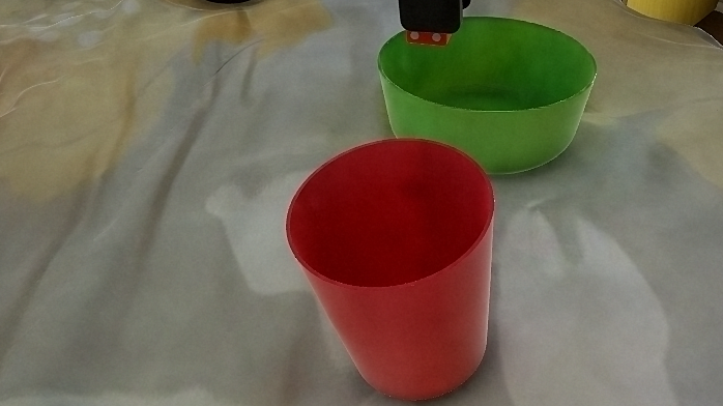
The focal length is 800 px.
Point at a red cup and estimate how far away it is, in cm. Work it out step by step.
Position in the image: (398, 206)
Endpoints: (381, 392), (393, 139)
Span in pixels = sqrt((393 - 381)**2 + (392 - 139)**2) = 253 px
Actual span ~ 10.1 cm
Distance from the camera = focal length * actual span / span in pixels = 800 * 10.1 / 253 = 31.9 cm
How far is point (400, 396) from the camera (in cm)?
32.3
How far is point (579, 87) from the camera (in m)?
0.46
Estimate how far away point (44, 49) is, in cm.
56.0
